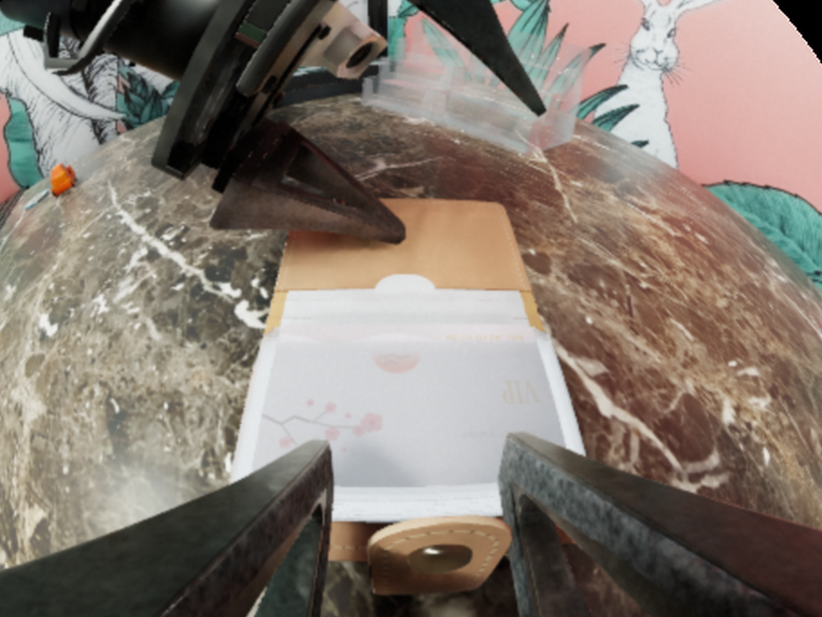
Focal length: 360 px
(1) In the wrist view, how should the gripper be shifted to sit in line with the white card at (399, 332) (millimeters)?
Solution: Left 2 mm / up 15 mm.
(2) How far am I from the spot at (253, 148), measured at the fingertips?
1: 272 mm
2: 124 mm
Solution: 2
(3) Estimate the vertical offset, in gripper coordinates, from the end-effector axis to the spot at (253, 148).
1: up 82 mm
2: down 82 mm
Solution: 1
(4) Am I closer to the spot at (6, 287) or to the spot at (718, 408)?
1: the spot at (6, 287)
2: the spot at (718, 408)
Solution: 2
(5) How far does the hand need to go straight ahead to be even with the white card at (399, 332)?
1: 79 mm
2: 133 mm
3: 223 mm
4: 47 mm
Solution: 4
